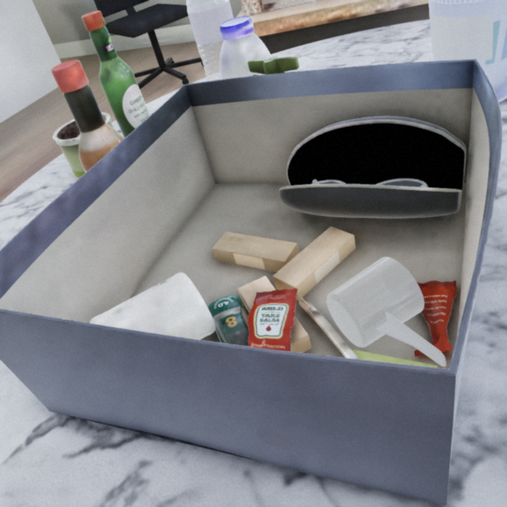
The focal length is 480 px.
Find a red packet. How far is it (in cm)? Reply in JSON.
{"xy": [272, 315], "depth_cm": 33.7}
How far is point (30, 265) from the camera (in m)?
0.33
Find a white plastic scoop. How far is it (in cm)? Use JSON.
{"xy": [389, 288], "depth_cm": 30.6}
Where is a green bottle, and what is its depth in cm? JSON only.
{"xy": [119, 80], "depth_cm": 65.9}
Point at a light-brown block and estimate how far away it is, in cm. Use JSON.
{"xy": [310, 263], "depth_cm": 38.2}
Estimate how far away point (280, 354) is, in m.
0.19
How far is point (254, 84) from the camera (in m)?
0.45
